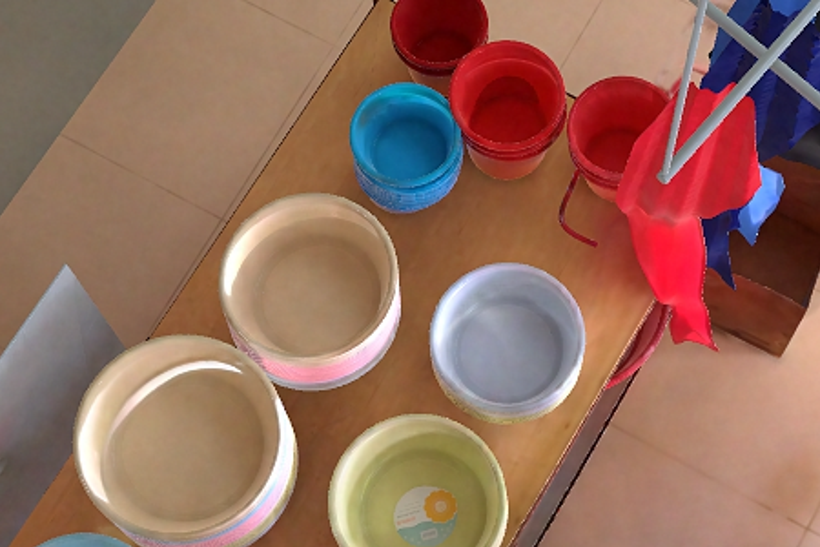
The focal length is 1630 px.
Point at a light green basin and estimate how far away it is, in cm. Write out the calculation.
Location: (418, 515)
Edges: (328, 502), (506, 502)
Size in the image = 506 - 328 = 178 px
True size ≈ 36.4 cm
Depth = focal length · true size / size in the image = 1630 · 36.4 / 178 = 333.3 cm
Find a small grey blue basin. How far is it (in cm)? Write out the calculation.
Location: (511, 354)
Edges: (430, 338), (584, 338)
Size in the image = 584 - 430 = 154 px
True size ≈ 32.4 cm
Depth = focal length · true size / size in the image = 1630 · 32.4 / 154 = 342.9 cm
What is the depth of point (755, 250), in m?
4.466
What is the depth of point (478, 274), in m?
3.466
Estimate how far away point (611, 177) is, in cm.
348.6
